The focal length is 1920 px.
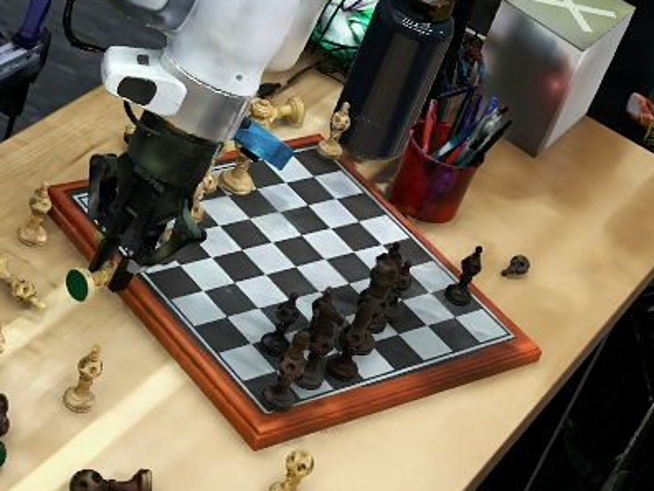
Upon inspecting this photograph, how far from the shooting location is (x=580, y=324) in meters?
2.025

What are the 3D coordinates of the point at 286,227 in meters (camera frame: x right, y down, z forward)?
(-0.041, -0.019, 1.964)

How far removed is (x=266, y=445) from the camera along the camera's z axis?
5.627 ft

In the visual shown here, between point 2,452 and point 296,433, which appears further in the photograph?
point 296,433

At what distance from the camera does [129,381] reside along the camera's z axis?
5.686 ft

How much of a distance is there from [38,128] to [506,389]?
55.5 cm

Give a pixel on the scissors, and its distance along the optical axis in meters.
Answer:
(461, 85), 2.091 meters

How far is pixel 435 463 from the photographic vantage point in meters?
1.775

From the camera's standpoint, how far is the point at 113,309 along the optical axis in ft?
5.922

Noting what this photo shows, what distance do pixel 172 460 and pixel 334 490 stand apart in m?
0.148

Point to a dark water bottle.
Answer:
[395,60]

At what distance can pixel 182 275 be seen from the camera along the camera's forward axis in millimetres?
1847

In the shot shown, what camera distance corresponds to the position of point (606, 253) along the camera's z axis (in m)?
2.151

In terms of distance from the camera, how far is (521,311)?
6.596 feet

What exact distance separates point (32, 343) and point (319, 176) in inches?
17.57

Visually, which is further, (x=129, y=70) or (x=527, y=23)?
(x=527, y=23)

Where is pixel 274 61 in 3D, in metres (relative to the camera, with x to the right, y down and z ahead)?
(-0.060, -0.211, 2.218)

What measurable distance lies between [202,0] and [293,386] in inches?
14.77

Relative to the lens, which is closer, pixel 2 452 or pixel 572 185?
pixel 2 452
